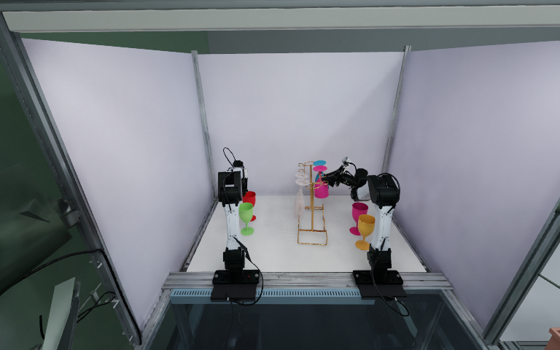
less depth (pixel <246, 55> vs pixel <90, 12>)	pixel <90, 12>
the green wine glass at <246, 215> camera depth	1.279 metres
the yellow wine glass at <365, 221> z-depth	1.238 metres
